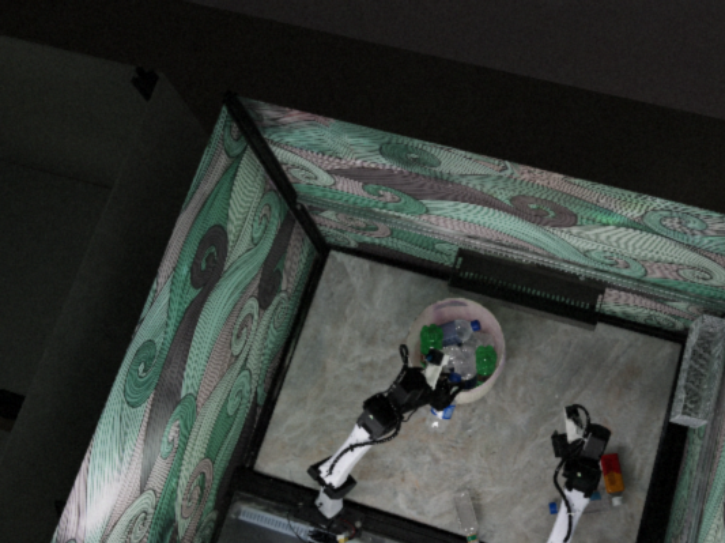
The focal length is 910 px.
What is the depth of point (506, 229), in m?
2.287
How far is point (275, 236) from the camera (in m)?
2.496
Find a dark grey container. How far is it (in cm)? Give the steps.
Pixel: (588, 321)
Opposite edges: (520, 311), (532, 266)
Span in pixels = √((532 − 520)² + (311 − 266)²) = 47 px
True span ≈ 12.2 cm
Distance = focal length × true span / span in pixels = 910 × 12.2 / 47 = 236.2 cm
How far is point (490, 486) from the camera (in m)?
2.590
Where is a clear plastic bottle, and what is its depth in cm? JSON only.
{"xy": [464, 500], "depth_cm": 253.5}
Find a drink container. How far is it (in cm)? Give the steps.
Pixel: (611, 485)
Opposite edges: (608, 453), (617, 499)
Span in pixels = √((617 − 608)² + (499 − 453)²) = 47 px
True span ≈ 12.6 cm
Distance = focal length × true span / span in pixels = 910 × 12.6 / 47 = 244.0 cm
